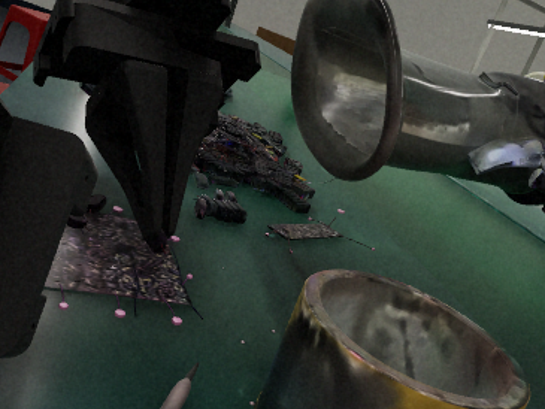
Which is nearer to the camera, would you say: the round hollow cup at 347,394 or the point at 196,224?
round hollow cup at 347,394

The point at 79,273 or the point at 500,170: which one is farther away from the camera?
point at 500,170

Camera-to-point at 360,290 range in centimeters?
25.0

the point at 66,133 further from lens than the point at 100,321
no

